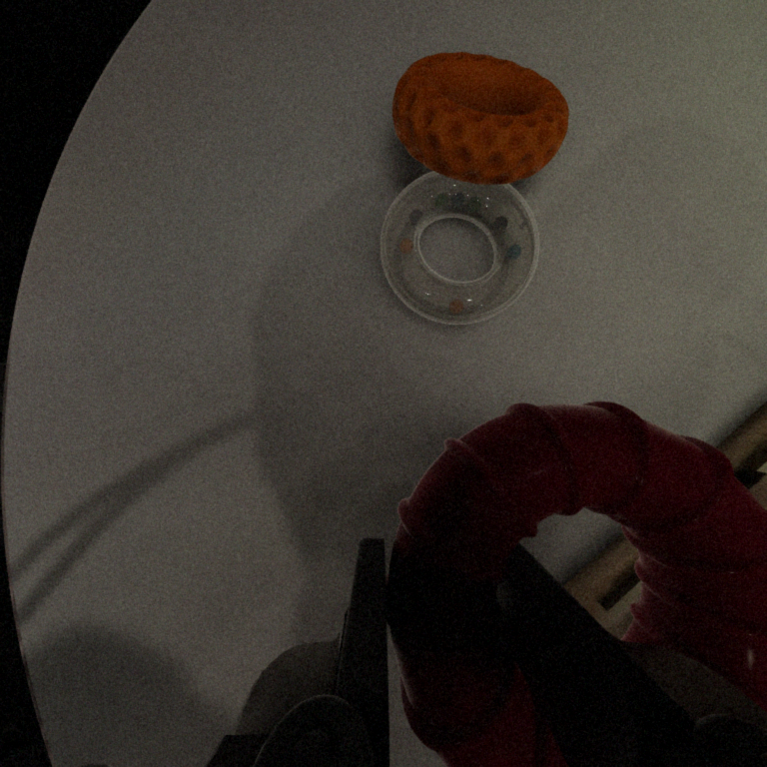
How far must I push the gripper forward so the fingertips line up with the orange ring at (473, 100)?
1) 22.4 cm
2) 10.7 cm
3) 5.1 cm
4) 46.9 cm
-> 3)
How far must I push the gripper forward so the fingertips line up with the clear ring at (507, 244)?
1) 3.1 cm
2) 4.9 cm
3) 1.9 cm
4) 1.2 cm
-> 2)
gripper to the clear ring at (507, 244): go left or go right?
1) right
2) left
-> 1)
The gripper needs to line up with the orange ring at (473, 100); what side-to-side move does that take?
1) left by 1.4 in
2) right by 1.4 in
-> 2)
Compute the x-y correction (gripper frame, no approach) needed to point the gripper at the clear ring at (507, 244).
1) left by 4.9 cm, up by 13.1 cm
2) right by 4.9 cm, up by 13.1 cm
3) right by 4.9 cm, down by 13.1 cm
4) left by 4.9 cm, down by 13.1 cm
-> 2)
